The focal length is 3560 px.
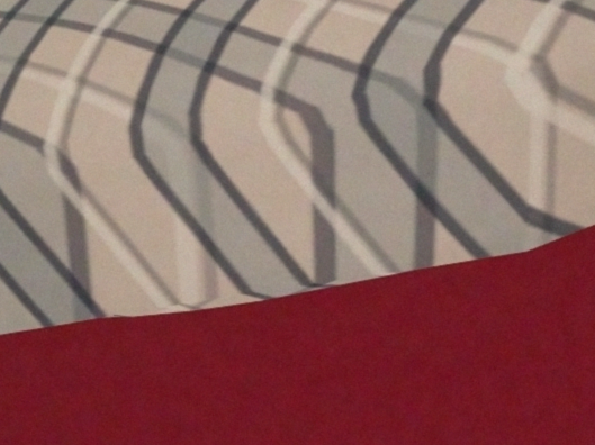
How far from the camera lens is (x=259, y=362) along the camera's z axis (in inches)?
41.75

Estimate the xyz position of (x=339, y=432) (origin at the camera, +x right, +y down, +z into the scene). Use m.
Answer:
(0.012, 0.060, 1.016)

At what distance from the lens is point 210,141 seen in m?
1.042

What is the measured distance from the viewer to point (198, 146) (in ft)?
3.424

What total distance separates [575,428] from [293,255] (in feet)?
0.400

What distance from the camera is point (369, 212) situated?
1055mm

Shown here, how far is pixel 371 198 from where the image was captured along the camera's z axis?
1052mm

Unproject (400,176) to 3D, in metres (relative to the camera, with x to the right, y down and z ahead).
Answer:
(0.030, -0.013, 1.046)

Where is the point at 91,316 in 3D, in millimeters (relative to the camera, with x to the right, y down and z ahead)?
(-63, 29, 1091)

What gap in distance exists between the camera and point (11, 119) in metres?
1.066

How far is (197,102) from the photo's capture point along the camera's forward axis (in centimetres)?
104.7

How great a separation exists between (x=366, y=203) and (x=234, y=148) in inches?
1.70

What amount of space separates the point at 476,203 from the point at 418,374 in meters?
0.057

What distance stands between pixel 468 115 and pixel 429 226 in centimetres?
4.2

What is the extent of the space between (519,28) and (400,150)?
0.162 ft

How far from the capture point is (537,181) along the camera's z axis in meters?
1.050

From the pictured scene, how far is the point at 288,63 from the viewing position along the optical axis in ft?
3.437

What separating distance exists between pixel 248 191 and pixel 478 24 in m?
0.084
